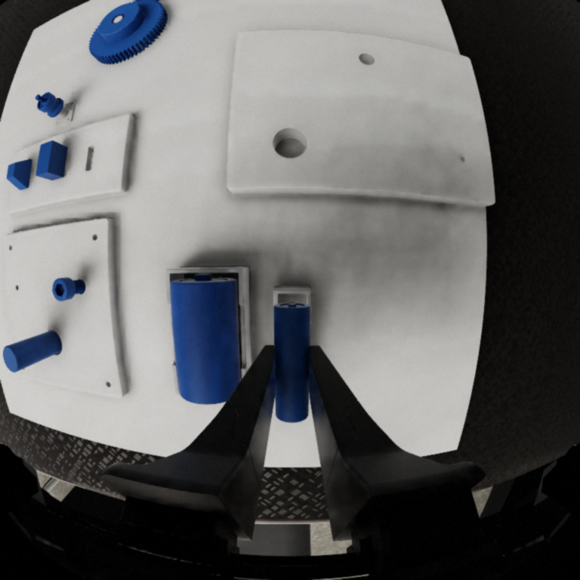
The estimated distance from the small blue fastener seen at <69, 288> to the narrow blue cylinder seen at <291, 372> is 127 mm.
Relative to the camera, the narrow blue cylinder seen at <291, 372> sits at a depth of 112 mm.
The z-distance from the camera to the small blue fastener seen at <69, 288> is 129 mm.
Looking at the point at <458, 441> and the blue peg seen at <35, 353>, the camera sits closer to the blue peg seen at <35, 353>.
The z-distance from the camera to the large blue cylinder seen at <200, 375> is 125 mm.
